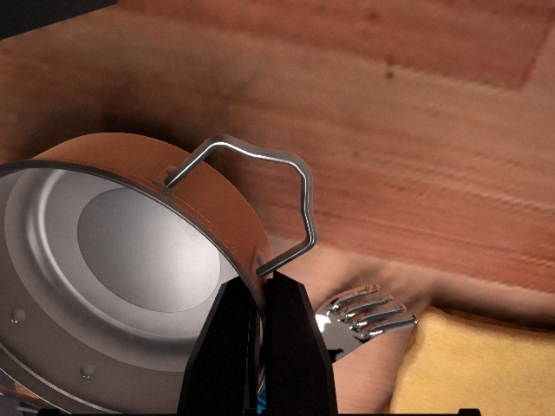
From the fork @ <342, 330> to point <101, 33> it is 13 centimeters.
The fork @ <342, 330> lies at roughly 18 centimeters from the camera.
The distance of point <363, 193> from point <406, 9> is about 6 centimeters.
Depth comparison of point <37, 250> and point <101, 33>: the farther is point <37, 250>.
From the lens, point <363, 193> is about 15 centimeters away.
Measured in 3D, the distance from point <448, 251> to point <135, 228> is 11 centimeters.
